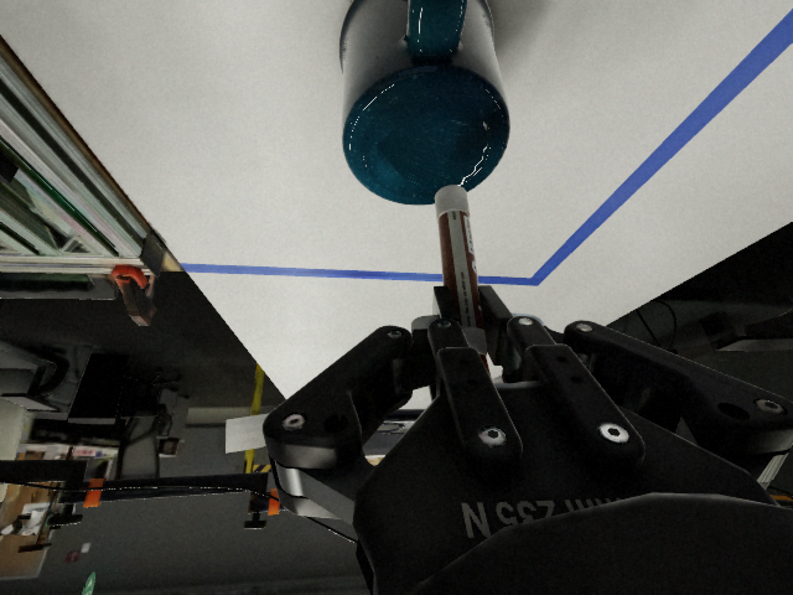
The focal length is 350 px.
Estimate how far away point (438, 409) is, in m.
0.09
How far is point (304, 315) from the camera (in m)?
0.63
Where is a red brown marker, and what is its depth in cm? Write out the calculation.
Location: (452, 203)
Endpoints: (442, 273), (476, 269)
Apparent span = sqrt((476 - 442)^2 + (273 - 269)^2) = 34 px
Actual span ≈ 1.6 cm
Depth = focal length * actual span / apparent span = 350 * 1.6 / 34 = 16.5 cm
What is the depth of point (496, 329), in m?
0.14
